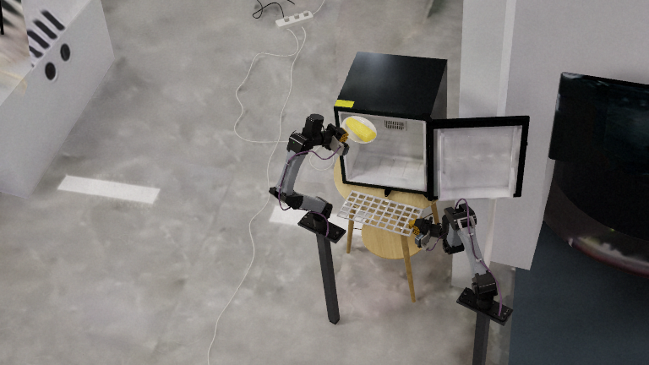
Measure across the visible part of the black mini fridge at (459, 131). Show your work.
Real size ~ 80.4 cm
Endpoints: (335, 120), (527, 138)
Size in the image = sqrt((527 - 335)**2 + (138 - 120)**2) = 193 px
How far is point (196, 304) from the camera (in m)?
4.132
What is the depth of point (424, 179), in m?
3.468
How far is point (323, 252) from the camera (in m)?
3.560
